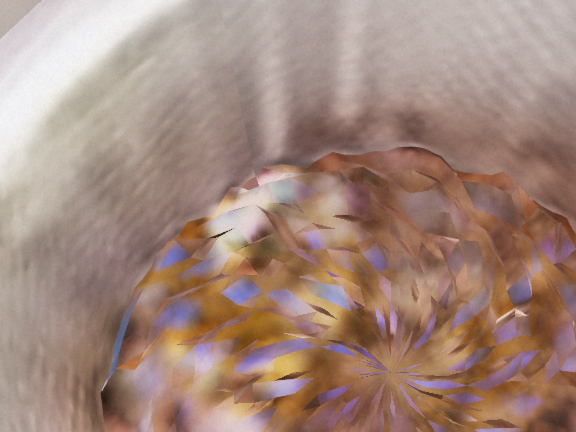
Prompt: the spot at (13, 373) or the spot at (210, 257) nearer to camera
Response: the spot at (13, 373)

Prompt: Work out how far the spot at (161, 70) is from the camera's viewpoint.
Response: about 8.4 centimetres

Prompt: i need the depth for the spot at (322, 149)
Response: about 10.5 centimetres

Prompt: Tell me the distance from the viewpoint to the spot at (351, 7).
Response: about 8.8 centimetres

Prompt: Tell me the distance between the camera and the spot at (235, 116).
Response: about 9.5 centimetres

Prompt: I want to know how far the spot at (235, 116) is from the spot at (351, 7).
Response: about 1.8 centimetres

